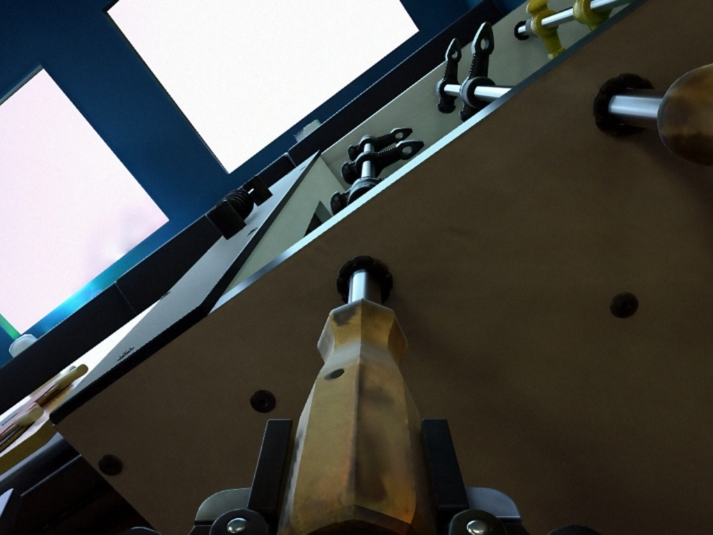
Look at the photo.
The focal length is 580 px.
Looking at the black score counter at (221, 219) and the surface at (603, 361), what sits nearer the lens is the surface at (603, 361).
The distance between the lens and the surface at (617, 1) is 55.0 cm.
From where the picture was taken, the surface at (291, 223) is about 57.1 cm away.
